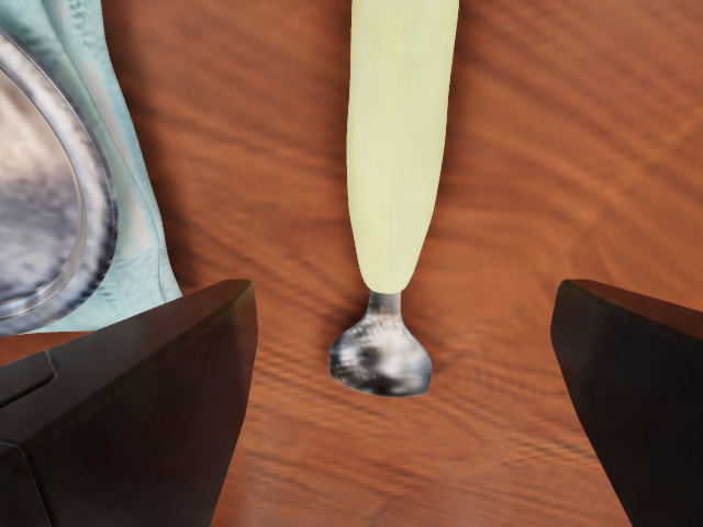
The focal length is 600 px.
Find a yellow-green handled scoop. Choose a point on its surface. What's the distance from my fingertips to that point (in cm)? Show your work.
Where the fingertips would meet: at (405, 300), depth ≈ 9.0 cm
Yellow-green handled scoop: at (393, 197), depth ≈ 13.3 cm
Forward = object depth − fingertip depth = 13.3 − 9.0 = 4.3 cm
Right of the fingertips ≈ 0.1 cm
Down from the fingertips ≈ -2.0 cm
Total distance = √(forward² + right² + down²) = √(4.3² + 0.1² + (-2.0)²) = 4.7 cm
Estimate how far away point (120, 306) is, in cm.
16.7
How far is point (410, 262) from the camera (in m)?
0.148
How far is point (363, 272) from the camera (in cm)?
15.4
